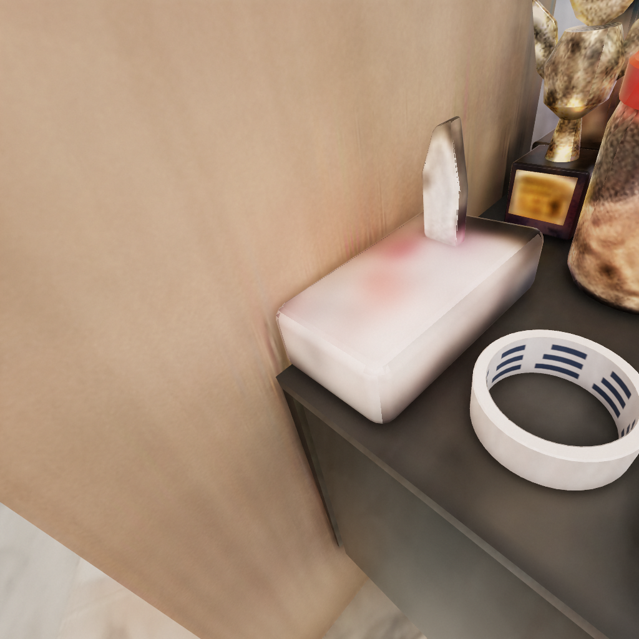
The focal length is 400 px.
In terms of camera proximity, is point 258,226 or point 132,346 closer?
point 132,346

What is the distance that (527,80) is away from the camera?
409mm

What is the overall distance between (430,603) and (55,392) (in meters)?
0.36

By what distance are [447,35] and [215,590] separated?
0.51m

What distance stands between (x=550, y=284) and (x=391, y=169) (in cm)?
17.2

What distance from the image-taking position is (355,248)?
1.062 feet

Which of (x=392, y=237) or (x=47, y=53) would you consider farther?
(x=392, y=237)

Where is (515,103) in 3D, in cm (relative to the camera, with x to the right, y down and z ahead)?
(20.2, -22.1, 41.1)

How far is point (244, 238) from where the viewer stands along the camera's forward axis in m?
0.25

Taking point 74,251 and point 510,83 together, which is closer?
point 74,251

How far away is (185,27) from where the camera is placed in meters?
0.18

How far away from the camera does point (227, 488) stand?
1.088ft

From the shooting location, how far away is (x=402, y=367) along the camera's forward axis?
0.792 feet

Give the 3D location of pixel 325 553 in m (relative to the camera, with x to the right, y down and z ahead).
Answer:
(0.008, 0.305, 0.521)

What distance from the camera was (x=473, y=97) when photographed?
1.162 feet

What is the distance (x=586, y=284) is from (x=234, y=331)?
10.97 inches

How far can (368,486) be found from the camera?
308 millimetres

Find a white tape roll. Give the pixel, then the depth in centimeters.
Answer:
[501, 441], 22.3 centimeters
